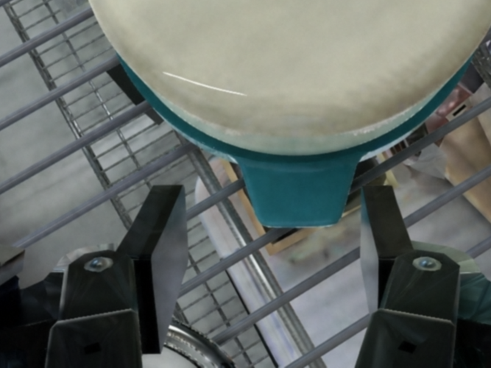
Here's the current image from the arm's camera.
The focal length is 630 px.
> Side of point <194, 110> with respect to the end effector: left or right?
left
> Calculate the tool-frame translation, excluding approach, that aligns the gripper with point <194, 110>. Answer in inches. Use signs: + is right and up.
(-0.8, 1.0)
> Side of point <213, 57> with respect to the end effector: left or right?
left
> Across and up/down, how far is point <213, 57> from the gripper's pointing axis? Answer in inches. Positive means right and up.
(-0.6, 1.5)
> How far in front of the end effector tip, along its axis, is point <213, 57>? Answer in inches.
0.4
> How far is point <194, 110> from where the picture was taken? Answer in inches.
6.3
